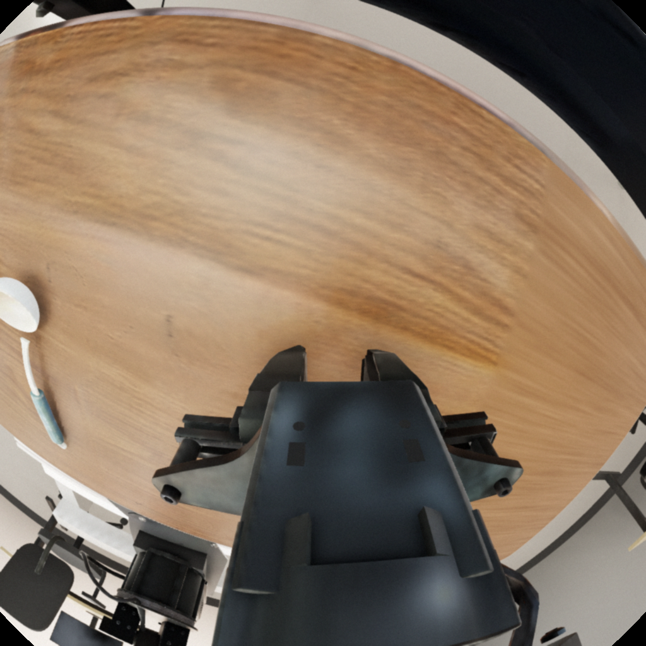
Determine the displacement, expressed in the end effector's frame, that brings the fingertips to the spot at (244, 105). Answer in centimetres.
left 4.0 centimetres, up 11.6 centimetres, forward 2.7 centimetres
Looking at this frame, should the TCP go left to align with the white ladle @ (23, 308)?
yes
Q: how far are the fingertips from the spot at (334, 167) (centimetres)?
about 8.8 centimetres
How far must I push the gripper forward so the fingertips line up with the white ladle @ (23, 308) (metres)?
about 0.019 metres
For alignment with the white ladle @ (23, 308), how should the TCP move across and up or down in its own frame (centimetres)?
left 21.4 centimetres, up 2.5 centimetres
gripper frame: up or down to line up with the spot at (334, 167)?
up
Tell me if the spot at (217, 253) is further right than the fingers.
no
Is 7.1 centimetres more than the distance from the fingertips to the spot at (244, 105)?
no
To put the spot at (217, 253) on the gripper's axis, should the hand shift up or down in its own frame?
up
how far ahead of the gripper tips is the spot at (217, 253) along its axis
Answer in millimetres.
about 25 millimetres
